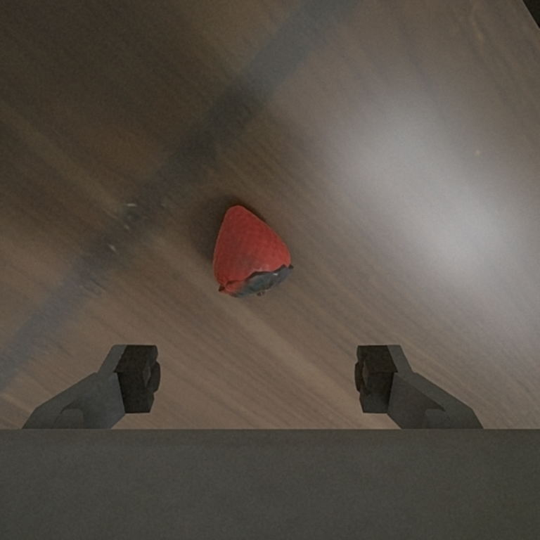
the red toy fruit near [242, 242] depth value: 21 cm
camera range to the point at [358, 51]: 20 cm
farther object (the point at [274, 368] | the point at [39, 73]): The point at [274, 368]
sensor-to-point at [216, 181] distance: 23 cm
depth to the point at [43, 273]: 26 cm
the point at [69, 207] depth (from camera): 24 cm
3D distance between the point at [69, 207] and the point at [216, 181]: 9 cm
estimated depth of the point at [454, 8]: 20 cm
